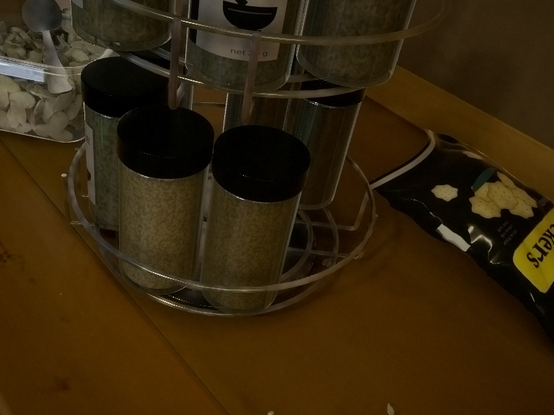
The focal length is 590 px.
The dark snack bag at pixel (x=543, y=235) has a depth from the camera of 14.4 in.
The distance between the lens and the spice rack at pixel (x=299, y=269) is 13.9 in.
The offset in depth of the spot at (x=425, y=160) relative to the spot at (x=36, y=274) is 3.0 in.
Measured from the camera, the spot at (x=283, y=270) sits behind the spot at (x=206, y=385) by 2.4 in.
